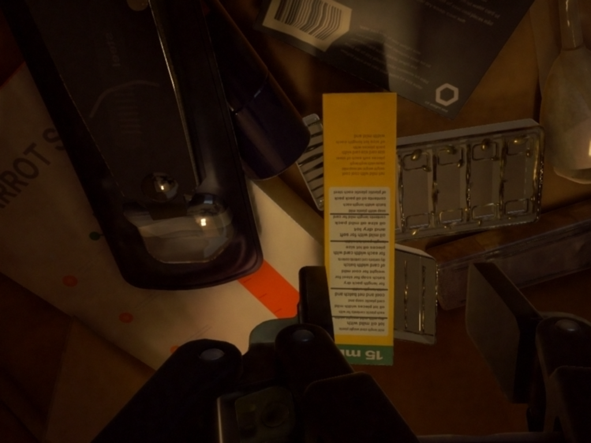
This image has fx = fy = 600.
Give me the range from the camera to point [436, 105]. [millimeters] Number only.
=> 243
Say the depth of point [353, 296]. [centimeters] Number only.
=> 22.4
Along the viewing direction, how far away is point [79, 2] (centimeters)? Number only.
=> 17.9
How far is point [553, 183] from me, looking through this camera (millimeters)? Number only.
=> 302
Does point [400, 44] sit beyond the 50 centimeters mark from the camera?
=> no
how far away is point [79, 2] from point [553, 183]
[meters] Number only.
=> 0.235
